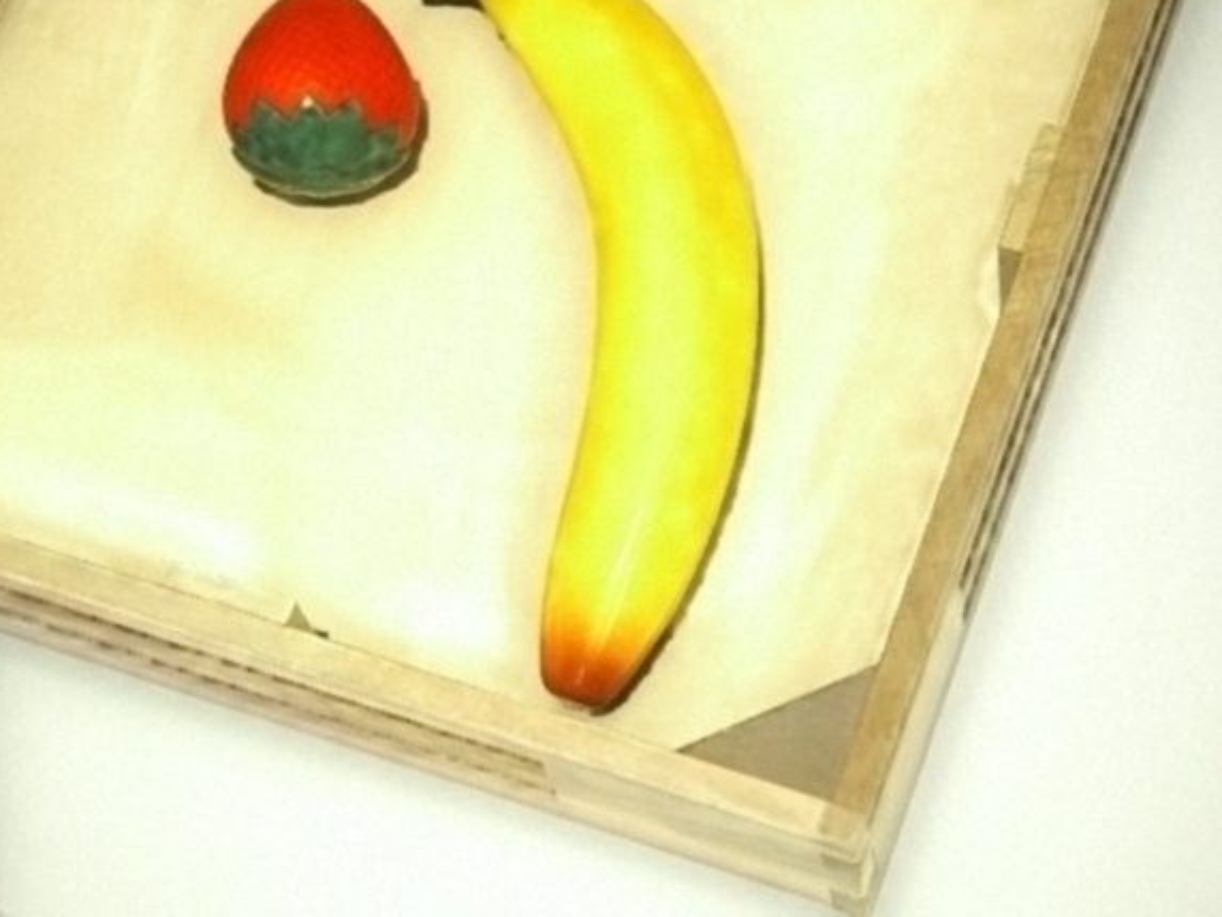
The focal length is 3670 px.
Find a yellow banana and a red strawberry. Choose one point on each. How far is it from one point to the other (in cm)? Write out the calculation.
Yellow banana: at (631, 464), depth ≈ 77.3 cm
Red strawberry: at (334, 120), depth ≈ 81.1 cm
Gap across the image ≈ 9.9 cm
Depth gap = 81.1 - 77.3 = 3.8 cm
Distance = √(gap across the image² + depth gap²) = √(9.9² + 3.8²) = 10.6 cm
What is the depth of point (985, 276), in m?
0.817
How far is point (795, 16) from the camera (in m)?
0.847
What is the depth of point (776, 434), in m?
0.809
